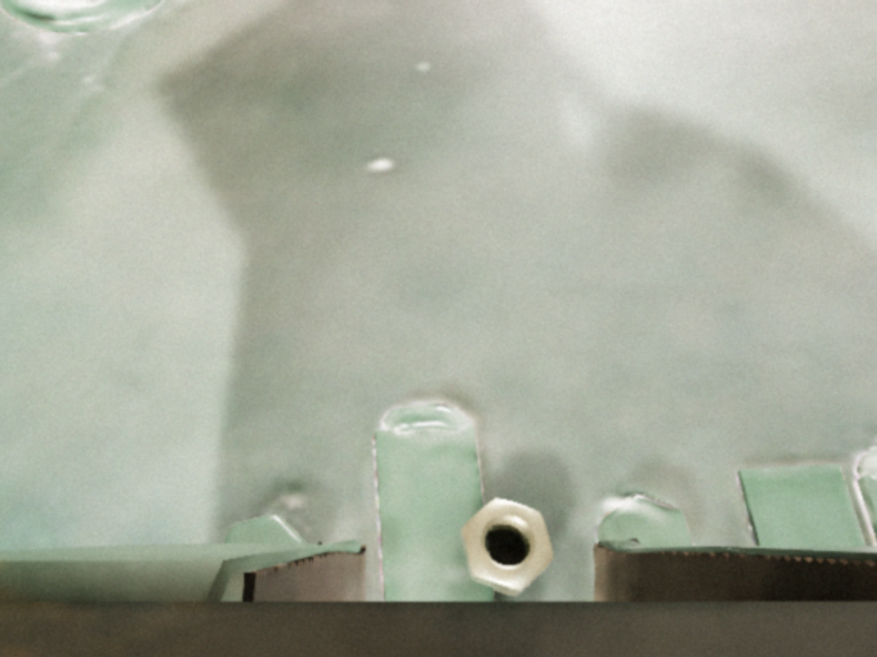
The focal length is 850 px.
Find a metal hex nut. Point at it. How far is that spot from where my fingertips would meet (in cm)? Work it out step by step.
Where the fingertips would meet: pixel (478, 598), depth ≈ 9.9 cm
Metal hex nut: pixel (521, 519), depth ≈ 15.5 cm
Ahead = object depth - fingertip depth = 15.5 - 9.9 = 5.6 cm
Right of the fingertips ≈ 1.4 cm
Down from the fingertips ≈ 0.3 cm
Distance = √(ahead² + right² + down²) = √(5.6² + 1.4² + 0.3²) = 5.8 cm
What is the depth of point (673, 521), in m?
0.16
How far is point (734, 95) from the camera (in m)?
0.21
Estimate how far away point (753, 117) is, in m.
0.21
